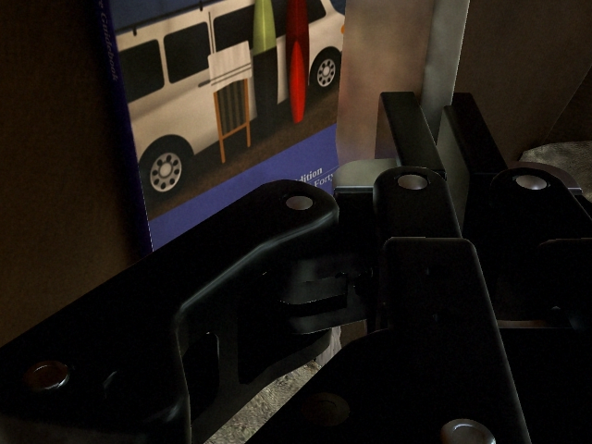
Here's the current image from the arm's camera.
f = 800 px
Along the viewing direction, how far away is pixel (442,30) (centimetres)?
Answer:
14.7
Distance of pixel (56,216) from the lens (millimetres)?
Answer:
305
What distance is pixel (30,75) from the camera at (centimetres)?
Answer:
27.7
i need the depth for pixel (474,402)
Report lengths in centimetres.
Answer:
7.9
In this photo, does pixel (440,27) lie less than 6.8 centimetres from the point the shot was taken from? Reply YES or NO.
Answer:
NO
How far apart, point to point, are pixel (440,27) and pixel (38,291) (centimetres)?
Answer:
21.7
